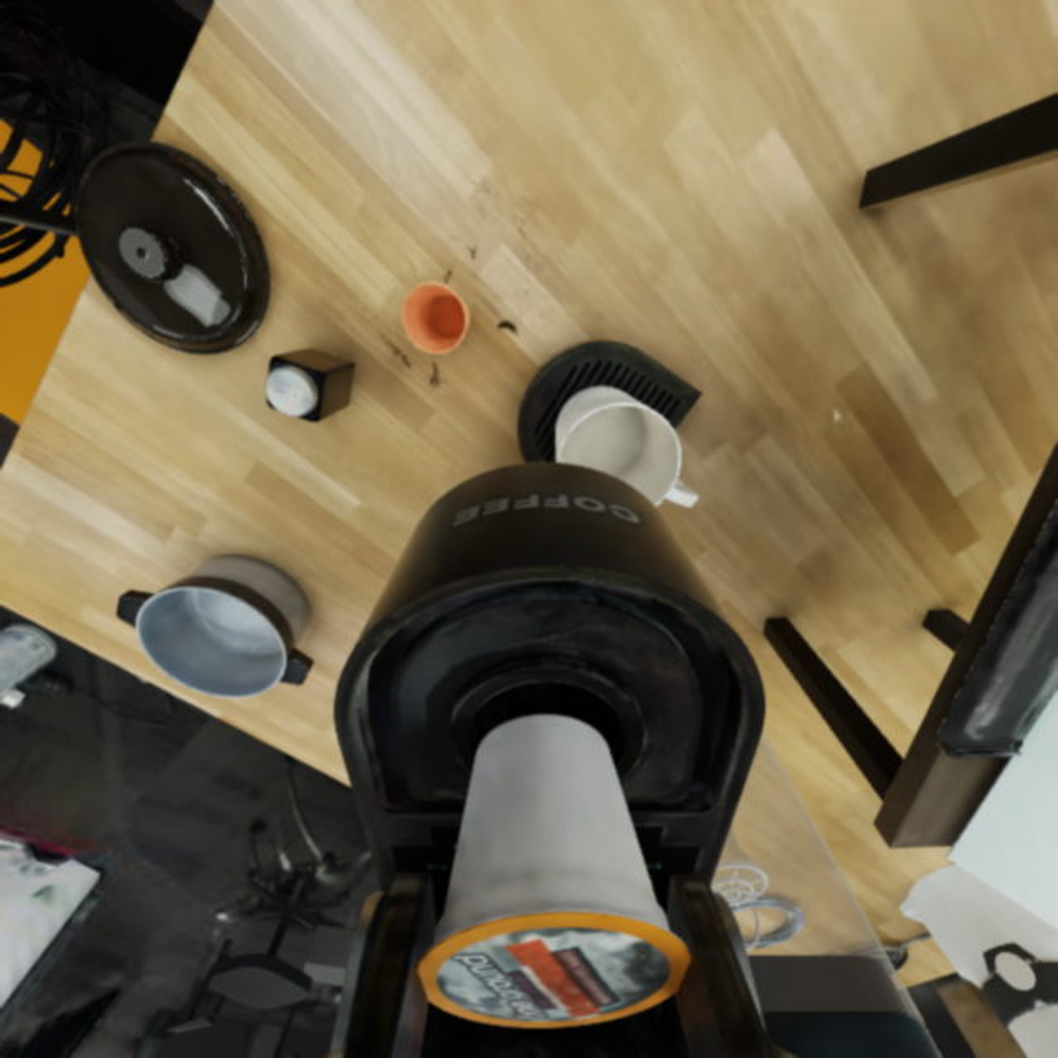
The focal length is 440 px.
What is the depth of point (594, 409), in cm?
24.3
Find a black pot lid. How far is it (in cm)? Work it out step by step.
Position in the image: (128, 220)
Edges: (114, 305), (231, 188)
Apparent span = √((231 − 114)² + (305 − 188)²) = 165 px
Actual span ≈ 11.6 cm
Distance from the camera = focal length × actual span ÷ apparent span = 440 × 11.6 ÷ 165 = 30.9 cm
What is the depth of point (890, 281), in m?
0.314
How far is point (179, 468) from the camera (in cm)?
37.7
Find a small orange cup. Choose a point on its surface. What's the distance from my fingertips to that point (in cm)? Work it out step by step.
Where the fingertips would meet: pixel (550, 893), depth ≈ 9.4 cm
Small orange cup: pixel (428, 331), depth ≈ 31.7 cm
Ahead = object depth − fingertip depth = 31.7 − 9.4 = 22.3 cm
Right of the fingertips ≈ -7.6 cm
Down from the fingertips ≈ -21.8 cm
Straight-line distance = √(ahead² + right² + down²) = √(22.3² + (-7.6)² + (-21.8)²) = 32.1 cm
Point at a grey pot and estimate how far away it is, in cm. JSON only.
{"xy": [233, 648], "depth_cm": 45.5}
